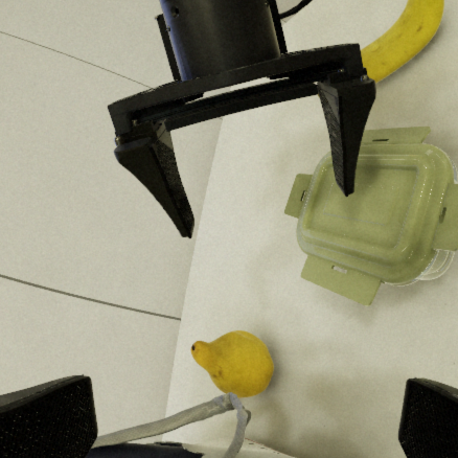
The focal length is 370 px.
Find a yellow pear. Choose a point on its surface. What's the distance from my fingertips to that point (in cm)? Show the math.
Where the fingertips would meet: at (247, 414), depth: about 10.5 cm
Yellow pear: at (250, 362), depth: about 35.6 cm
Ahead = object depth - fingertip depth = 35.6 - 10.5 = 25.1 cm
Right of the fingertips: about -0.5 cm
Down from the fingertips: about 6.9 cm
Distance = sqrt(ahead^2 + right^2 + down^2) = sqrt(25.1^2 + (-0.5)^2 + 6.9^2) = 26.0 cm
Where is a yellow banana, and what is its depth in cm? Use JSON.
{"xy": [397, 38], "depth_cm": 30.8}
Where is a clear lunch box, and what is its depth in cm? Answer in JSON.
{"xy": [441, 264], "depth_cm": 23.3}
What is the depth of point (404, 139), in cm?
24.7
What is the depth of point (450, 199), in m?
0.202
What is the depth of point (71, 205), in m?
0.554
